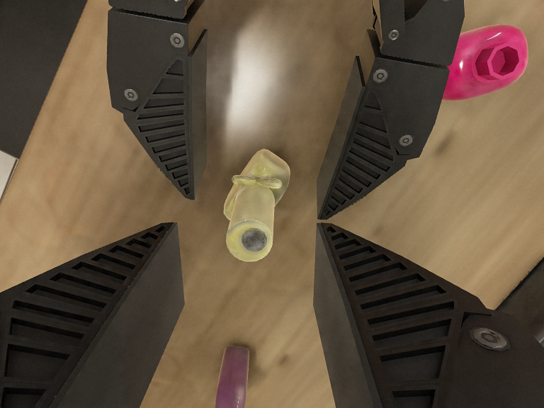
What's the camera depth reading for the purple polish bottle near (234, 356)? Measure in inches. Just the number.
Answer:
9
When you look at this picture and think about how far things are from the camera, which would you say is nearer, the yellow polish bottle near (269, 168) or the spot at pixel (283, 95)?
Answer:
yellow polish bottle near (269, 168)
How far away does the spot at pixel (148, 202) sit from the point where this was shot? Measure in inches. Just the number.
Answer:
8
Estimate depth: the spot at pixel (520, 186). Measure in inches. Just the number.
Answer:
8
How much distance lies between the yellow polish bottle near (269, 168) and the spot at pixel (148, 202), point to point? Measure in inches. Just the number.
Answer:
3
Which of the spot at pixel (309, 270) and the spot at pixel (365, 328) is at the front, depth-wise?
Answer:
spot at pixel (365, 328)
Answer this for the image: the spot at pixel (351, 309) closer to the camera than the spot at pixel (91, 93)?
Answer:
yes
